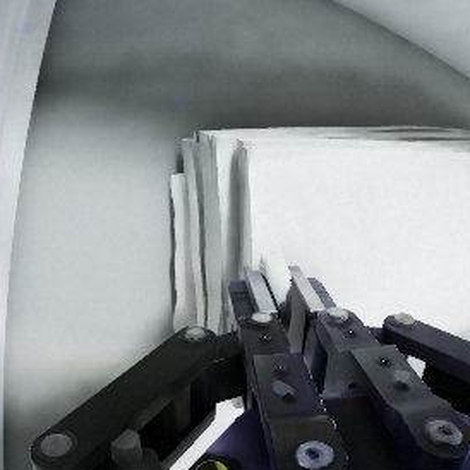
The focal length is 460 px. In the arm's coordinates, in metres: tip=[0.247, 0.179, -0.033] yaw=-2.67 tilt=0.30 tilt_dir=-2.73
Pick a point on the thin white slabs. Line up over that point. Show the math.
Thin white slabs: at (194, 270)
Spot straight below the gripper: (251, 274)
Error right in the image ≈ -0.014 m
Error up in the image ≈ -0.007 m
Image right, in the arm's axes = (cos(yaw), sin(yaw)) = (cos(-2.67), sin(-2.67)) = (-0.891, -0.454)
Image up, in the arm's axes = (-sin(yaw), cos(yaw)) = (0.454, -0.891)
Move = error right * image right + error up * image up = -0.014 * (-0.891, -0.454) + (-0.007) * (0.454, -0.891) = (0.009, 0.013) m
New position = tip + move = (0.247, 0.179) + (0.009, 0.013) = (0.256, 0.192) m
Length of the move = sqrt(0.009^2 + 0.013^2) = 0.016 m
Lined up before moving (within 0.02 m)? 0.016 < 0.02, so yes
